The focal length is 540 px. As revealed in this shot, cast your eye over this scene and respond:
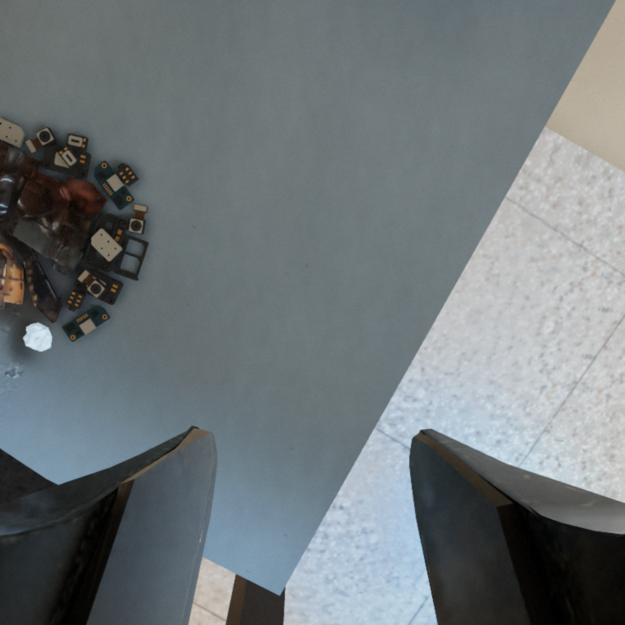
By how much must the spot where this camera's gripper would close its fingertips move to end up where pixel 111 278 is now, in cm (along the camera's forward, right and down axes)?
(22.4, -12.8, -4.7)

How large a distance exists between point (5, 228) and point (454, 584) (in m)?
0.345

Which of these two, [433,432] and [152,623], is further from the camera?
[433,432]

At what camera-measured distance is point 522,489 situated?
7.2 centimetres

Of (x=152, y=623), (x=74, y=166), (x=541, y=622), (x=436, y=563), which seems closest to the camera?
(x=541, y=622)

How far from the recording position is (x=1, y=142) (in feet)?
1.099

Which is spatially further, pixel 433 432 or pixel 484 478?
pixel 433 432

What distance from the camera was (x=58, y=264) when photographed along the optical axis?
34.7cm

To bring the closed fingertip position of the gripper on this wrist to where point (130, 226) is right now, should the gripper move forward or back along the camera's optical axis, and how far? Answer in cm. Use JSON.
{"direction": "forward", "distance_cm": 21.9}

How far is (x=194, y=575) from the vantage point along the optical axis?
10.8cm

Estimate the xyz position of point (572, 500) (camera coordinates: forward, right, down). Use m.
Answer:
(0.066, 0.032, 0.023)

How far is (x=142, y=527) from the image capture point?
0.077 meters

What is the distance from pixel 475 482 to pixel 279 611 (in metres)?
0.510

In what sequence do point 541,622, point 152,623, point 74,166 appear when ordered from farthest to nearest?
point 74,166
point 152,623
point 541,622

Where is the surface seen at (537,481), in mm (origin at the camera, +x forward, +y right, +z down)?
(76, 31, 23)

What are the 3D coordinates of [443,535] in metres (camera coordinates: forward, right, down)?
(0.097, 0.023, 0.040)

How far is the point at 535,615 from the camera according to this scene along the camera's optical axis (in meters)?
0.059

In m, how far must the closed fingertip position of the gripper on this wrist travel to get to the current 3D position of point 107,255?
0.262

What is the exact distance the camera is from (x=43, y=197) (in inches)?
13.17

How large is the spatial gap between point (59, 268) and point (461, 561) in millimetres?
327

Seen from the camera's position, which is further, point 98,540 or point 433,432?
point 433,432

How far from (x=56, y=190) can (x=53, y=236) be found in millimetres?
28

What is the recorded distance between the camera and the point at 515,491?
0.232 ft

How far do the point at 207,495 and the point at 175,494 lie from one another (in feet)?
0.090

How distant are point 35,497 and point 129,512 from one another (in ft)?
0.040

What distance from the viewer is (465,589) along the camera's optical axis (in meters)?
0.083

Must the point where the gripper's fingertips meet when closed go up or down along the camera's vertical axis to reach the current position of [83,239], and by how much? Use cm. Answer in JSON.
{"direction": "up", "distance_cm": 7.2}
